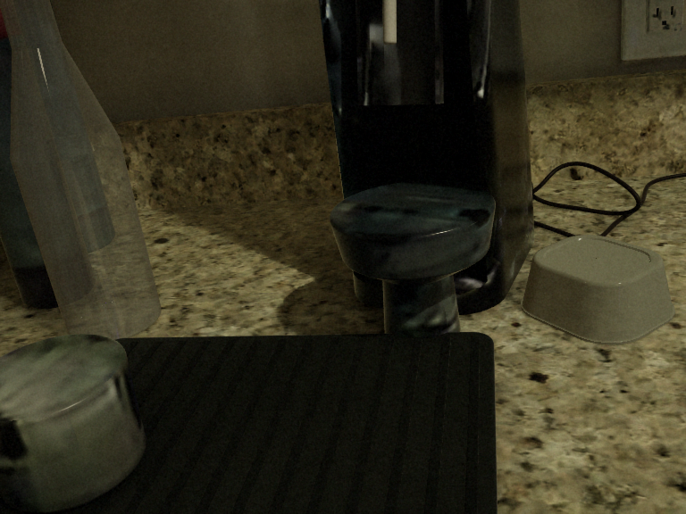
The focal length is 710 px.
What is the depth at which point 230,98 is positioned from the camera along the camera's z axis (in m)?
0.79

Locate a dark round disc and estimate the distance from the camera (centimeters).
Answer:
(405, 246), 42.4 centimeters

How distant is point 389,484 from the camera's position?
356 mm

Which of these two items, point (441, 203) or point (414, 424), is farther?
point (441, 203)

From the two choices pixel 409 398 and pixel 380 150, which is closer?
pixel 409 398

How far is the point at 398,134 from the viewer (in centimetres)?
56.3

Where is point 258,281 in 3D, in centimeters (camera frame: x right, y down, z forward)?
(-7.4, 2.1, 62.2)

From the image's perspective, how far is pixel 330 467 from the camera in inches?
14.70

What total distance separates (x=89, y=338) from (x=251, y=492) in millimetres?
129

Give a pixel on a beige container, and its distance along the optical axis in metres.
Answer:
(585,271), 0.479 metres

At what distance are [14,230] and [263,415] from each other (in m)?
0.30

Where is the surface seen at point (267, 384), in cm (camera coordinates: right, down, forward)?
(-4.8, 8.1, 45.3)

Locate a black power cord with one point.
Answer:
[606,231]

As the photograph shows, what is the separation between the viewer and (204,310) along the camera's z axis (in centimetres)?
58.5

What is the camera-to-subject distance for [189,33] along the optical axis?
0.77 meters

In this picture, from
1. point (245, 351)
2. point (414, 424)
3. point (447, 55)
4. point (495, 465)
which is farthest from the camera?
point (447, 55)

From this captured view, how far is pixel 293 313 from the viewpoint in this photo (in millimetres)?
560

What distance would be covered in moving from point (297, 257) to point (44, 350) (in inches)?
11.51

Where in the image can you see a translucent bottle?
(77,217)

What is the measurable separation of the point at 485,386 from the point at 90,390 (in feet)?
0.72

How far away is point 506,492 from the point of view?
0.36 m
